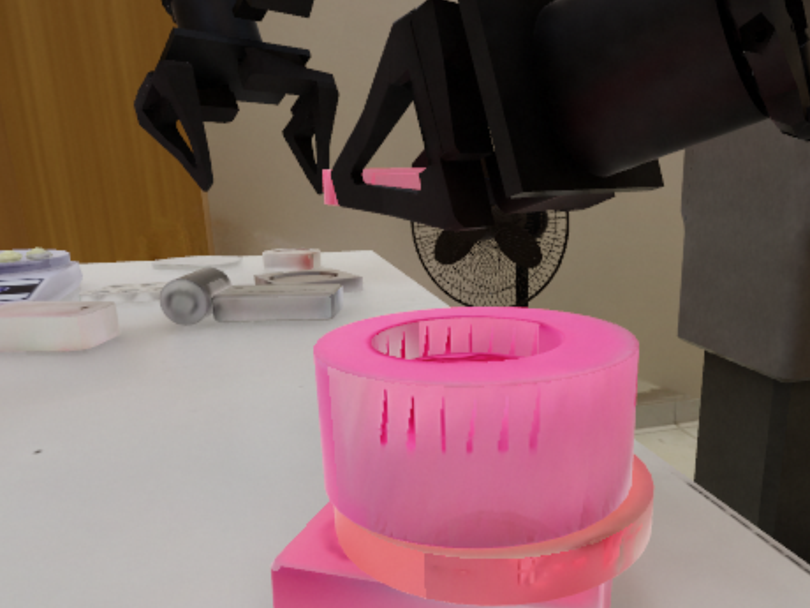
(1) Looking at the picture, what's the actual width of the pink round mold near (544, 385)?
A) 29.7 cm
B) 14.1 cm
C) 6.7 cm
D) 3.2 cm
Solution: C) 6.7 cm
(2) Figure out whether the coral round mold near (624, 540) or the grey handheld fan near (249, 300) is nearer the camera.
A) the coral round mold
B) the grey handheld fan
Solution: A) the coral round mold
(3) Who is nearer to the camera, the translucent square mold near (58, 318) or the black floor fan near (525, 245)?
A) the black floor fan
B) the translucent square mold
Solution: B) the translucent square mold
